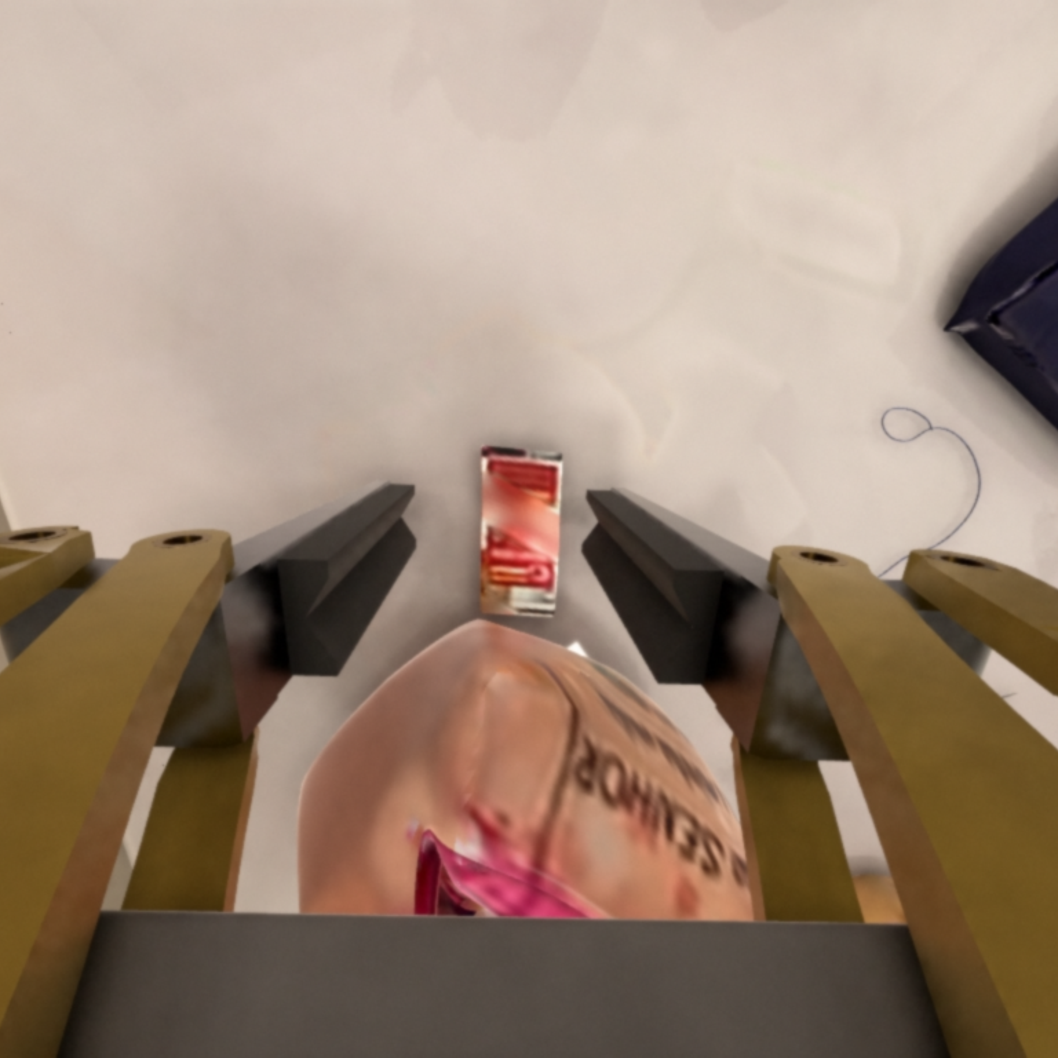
the red packet length estimate (inches): 2.4
width (the red packet) (inches): 1.1
the red packet camera distance (inches): 6.0
